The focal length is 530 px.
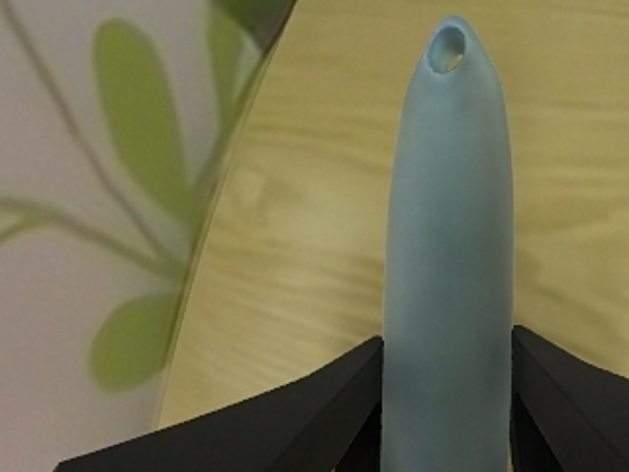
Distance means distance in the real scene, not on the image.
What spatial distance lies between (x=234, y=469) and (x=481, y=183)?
0.239 ft

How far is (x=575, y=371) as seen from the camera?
0.060 metres

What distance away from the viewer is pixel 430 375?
0.290ft

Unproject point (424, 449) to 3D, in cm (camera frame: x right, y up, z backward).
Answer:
(1.7, -3.7, -8.5)

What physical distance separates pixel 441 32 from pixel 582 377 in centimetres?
9.1

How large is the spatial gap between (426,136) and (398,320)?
38mm

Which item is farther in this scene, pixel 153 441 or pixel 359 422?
pixel 359 422

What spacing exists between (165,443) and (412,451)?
0.167 ft

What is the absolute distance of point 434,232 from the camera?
3.78 inches

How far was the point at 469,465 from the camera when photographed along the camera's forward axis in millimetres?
82

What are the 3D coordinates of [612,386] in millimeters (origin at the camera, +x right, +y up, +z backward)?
(33, -18, -52)

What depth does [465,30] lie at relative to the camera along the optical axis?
114 millimetres

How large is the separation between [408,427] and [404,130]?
0.202ft

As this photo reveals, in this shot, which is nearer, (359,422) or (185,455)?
(185,455)

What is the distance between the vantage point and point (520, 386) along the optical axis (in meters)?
0.080

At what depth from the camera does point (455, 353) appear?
88 millimetres

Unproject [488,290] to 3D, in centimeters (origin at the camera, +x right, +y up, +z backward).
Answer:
(3.1, -1.0, -9.1)

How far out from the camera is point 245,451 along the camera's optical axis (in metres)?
0.048

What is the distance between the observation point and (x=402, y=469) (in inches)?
3.39
